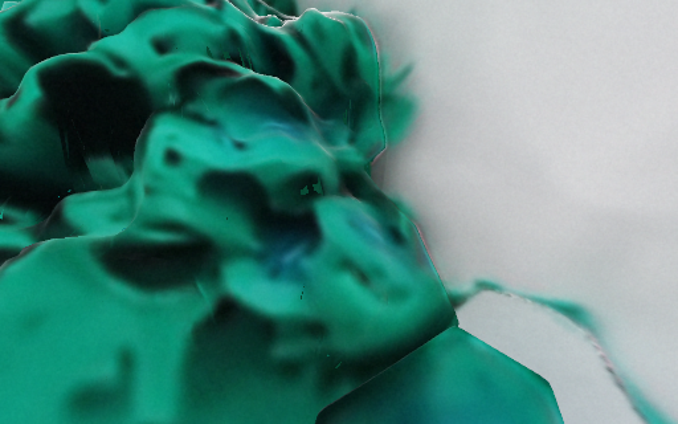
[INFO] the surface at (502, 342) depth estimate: 10.0 cm
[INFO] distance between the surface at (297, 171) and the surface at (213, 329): 6.1 cm
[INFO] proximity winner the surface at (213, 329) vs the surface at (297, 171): the surface at (213, 329)
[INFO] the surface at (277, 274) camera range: 10.7 cm
